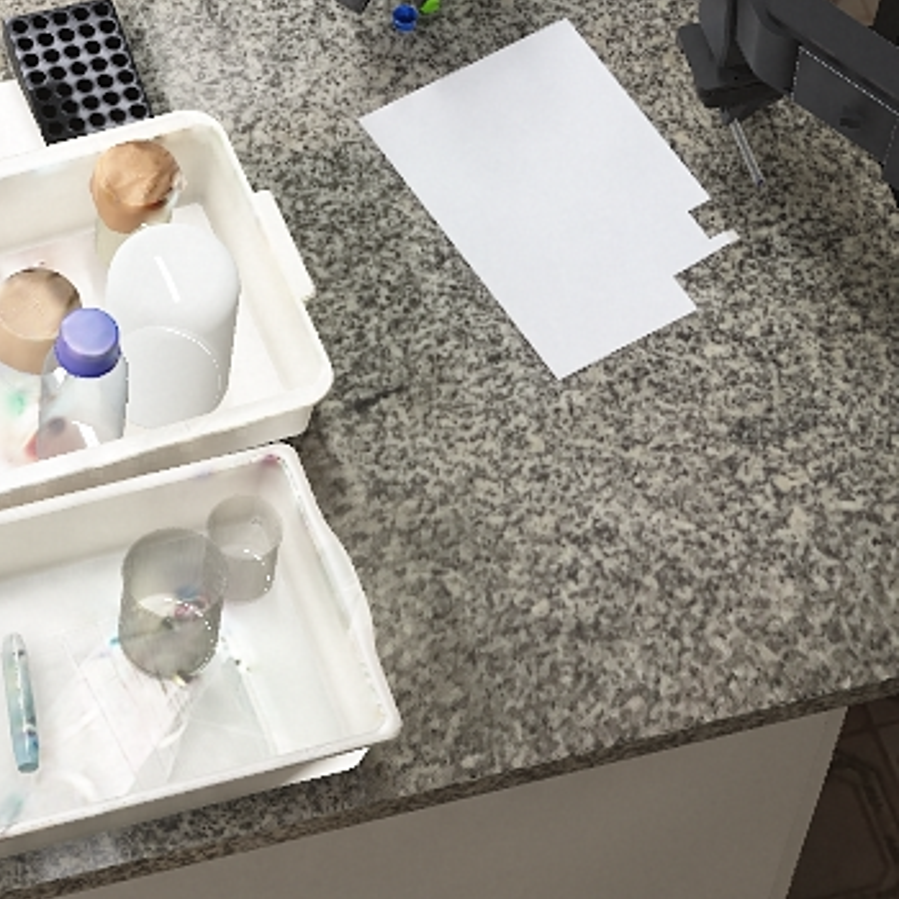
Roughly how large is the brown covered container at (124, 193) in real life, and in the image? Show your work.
Real size ≈ 7.5 cm
Edges: (92, 201), (179, 165)
Size in the image = √((179 − 92)² + (201 − 165)²) = 94 px
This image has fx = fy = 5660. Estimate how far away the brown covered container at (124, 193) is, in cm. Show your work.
Distance = focal length × real size ÷ size in the image = 5660 × 7.5 ÷ 94 = 451.6 cm
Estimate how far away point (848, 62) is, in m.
4.377
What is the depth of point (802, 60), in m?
4.403
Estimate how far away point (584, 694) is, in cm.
437.7
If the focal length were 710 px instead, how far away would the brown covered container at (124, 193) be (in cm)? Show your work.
Distance = focal length × real size ÷ size in the image = 710 × 7.5 ÷ 94 = 56.6 cm
